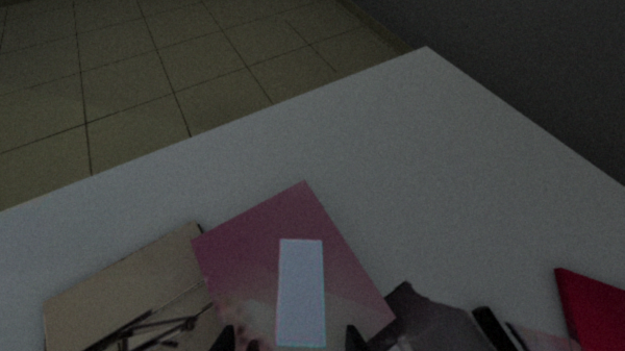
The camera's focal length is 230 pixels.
### Horizontal and vertical move so the jaws point at the dark marker (millimetres)? Count right and up as positive.
132, -49

### How big is the sideways gap from the hand to the white paper rectangle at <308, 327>, and which way (millimetres)? Use signs: + is right.
9

### Quick one: lateral offset from the jaws to the pink gift box at <248, 300> (millimetres)? Positive means right.
-23

### what is distance of pixel <323, 328> to the camera
Answer in millimetres.
116

### How much do I need to move up or down, in my own frame, to center the gripper on pixel <340, 81> (millimetres)? Count up as positive.
113

### Follow the gripper's pointing line: does it get within 9 millimetres of pixel <323, 328>?
no

### Compared with the jaws, is pixel <95, 289> on the left or the right?
left

